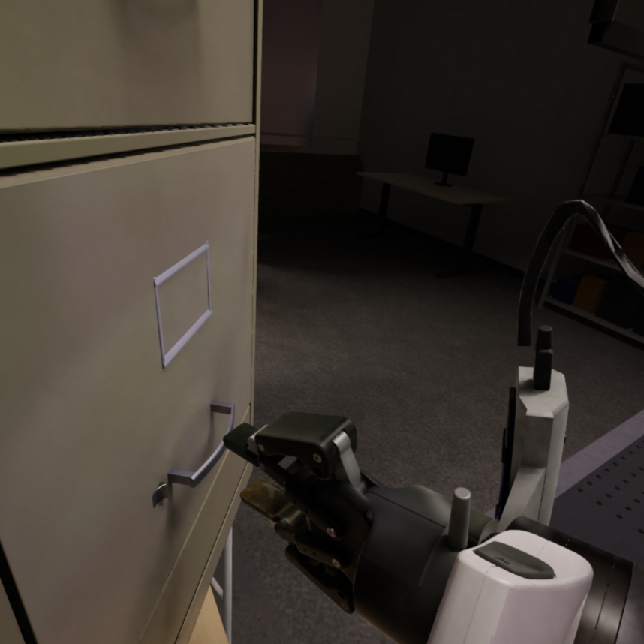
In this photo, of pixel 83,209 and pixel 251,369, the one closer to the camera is pixel 83,209.
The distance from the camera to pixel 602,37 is 0.688 metres.
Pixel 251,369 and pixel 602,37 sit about 0.715 metres from each other.
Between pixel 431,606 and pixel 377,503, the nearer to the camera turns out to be pixel 431,606.
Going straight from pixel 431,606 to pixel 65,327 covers 0.191 metres.
